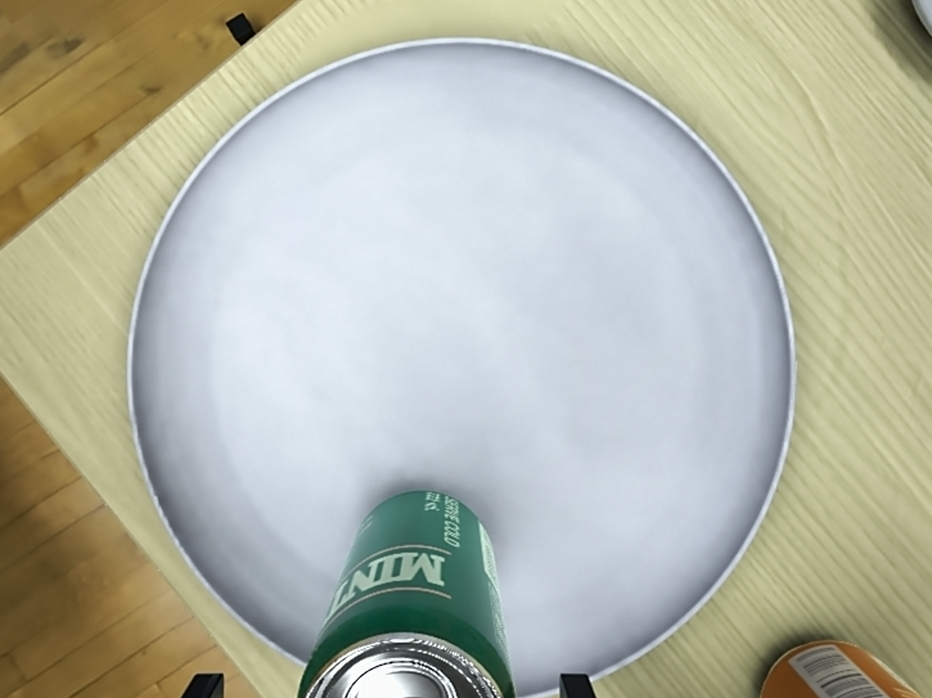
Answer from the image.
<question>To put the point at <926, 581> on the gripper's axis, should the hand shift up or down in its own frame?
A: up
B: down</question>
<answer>B</answer>
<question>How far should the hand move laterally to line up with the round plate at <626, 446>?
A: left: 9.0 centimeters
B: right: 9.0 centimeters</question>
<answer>B</answer>
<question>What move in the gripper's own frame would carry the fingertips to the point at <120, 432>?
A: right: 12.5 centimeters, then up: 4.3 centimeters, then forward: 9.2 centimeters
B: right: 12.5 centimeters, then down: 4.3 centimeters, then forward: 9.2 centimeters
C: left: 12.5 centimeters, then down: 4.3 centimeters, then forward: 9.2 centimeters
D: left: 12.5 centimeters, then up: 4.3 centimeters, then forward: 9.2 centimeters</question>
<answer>D</answer>
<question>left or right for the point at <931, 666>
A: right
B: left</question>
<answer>A</answer>
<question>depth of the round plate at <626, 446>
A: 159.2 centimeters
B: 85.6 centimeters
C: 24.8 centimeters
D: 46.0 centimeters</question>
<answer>C</answer>
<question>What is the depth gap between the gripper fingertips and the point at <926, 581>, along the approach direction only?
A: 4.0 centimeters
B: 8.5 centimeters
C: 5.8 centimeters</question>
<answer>B</answer>
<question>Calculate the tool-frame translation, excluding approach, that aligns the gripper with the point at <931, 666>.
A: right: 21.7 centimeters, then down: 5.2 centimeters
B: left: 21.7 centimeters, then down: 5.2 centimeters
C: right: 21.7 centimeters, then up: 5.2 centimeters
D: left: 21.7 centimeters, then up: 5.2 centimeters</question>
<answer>A</answer>
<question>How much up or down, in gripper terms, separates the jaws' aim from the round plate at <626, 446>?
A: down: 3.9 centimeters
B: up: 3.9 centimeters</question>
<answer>B</answer>
